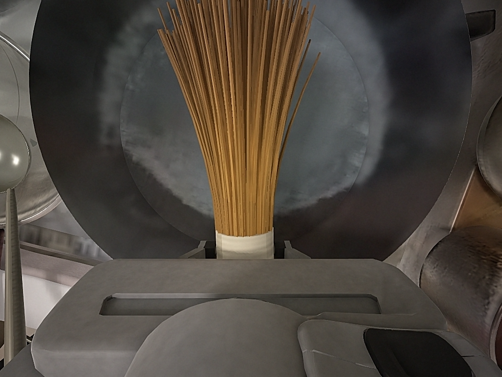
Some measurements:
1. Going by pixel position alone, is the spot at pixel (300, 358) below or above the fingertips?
below
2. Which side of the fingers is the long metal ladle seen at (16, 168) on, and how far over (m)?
0.393 meters left
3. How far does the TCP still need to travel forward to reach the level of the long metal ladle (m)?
0.203 meters
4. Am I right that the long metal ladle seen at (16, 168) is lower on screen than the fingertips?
no
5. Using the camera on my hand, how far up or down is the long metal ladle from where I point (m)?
0.042 meters up
